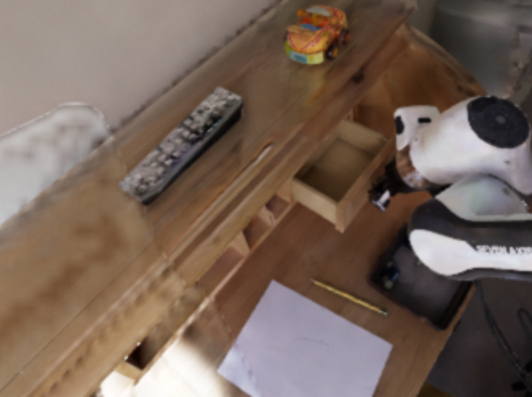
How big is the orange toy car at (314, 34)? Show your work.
Actual size: about 10.9 cm
Edges: (285, 34), (349, 34)
Size in the image = 349 - 285 = 64 px
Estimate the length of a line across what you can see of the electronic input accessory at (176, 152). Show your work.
Actual size: about 21.4 cm
Edges: (132, 196), (236, 95)
Size in the image = sqrt((236 - 132)^2 + (196 - 95)^2) = 145 px
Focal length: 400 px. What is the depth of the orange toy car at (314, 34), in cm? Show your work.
Depth = focal length * actual size / size in the image = 400 * 10.9 / 64 = 68.1 cm
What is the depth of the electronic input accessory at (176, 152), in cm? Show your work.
Depth = focal length * actual size / size in the image = 400 * 21.4 / 145 = 59.0 cm
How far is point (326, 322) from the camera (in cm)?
82.4
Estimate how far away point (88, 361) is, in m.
0.48
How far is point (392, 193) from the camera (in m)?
0.66
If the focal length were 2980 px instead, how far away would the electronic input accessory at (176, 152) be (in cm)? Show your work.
Depth = focal length * actual size / size in the image = 2980 * 21.4 / 145 = 439.8 cm
